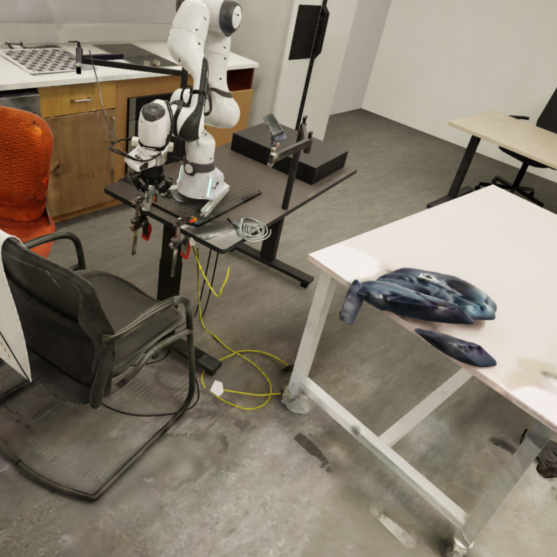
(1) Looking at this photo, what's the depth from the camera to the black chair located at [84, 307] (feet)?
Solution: 4.6
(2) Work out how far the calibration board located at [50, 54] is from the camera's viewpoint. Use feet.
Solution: 9.7
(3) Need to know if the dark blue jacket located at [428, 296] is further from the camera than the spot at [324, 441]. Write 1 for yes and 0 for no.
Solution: 0
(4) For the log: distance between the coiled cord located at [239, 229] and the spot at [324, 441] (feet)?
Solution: 3.2
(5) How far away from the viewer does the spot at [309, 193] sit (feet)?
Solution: 7.9
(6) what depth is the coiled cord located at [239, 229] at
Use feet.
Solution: 6.6
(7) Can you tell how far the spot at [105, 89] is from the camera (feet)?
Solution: 9.5
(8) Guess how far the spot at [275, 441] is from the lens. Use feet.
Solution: 7.2
